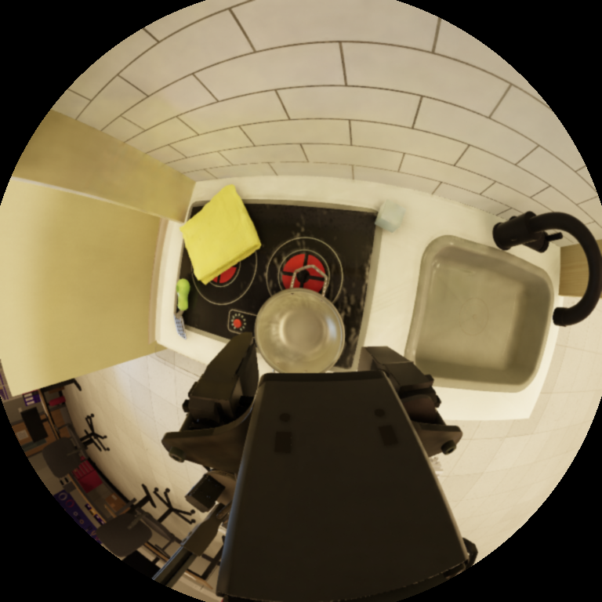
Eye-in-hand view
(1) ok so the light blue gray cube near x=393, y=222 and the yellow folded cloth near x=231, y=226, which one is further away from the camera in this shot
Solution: The yellow folded cloth.
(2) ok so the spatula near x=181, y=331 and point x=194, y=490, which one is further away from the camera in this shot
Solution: The spatula near x=181, y=331.
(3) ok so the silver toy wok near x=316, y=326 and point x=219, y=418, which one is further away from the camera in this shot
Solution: The silver toy wok near x=316, y=326.
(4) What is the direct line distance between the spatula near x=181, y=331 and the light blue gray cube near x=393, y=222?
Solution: 0.31 meters.
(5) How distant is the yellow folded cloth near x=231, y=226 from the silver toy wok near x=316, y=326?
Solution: 0.17 meters.
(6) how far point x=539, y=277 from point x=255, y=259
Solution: 0.40 meters.
